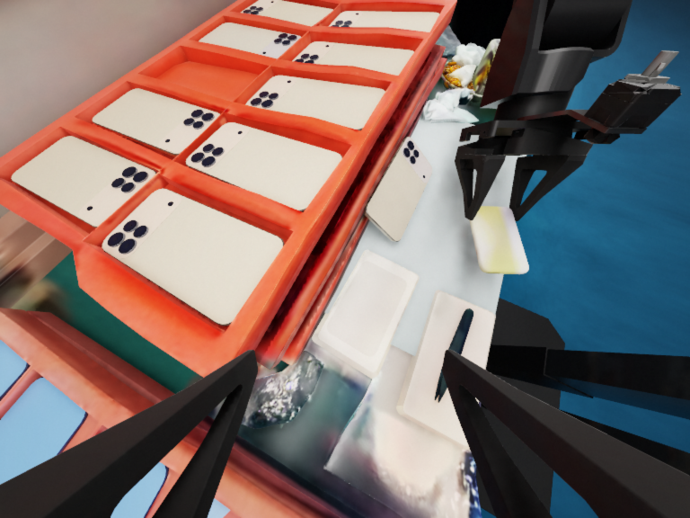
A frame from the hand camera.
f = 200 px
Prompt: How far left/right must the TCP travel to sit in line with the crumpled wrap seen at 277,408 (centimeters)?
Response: left: 7.8 cm

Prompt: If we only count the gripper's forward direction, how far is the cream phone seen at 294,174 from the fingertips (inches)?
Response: about 5.2 in

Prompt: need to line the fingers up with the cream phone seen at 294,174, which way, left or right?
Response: left

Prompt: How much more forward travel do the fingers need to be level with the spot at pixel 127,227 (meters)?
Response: about 0.105 m

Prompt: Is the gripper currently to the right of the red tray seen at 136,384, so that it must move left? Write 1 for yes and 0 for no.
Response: 1

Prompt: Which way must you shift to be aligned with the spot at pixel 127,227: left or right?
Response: left

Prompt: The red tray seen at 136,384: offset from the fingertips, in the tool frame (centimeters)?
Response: left: 24.3 cm, then down: 13.0 cm, then forward: 8.9 cm

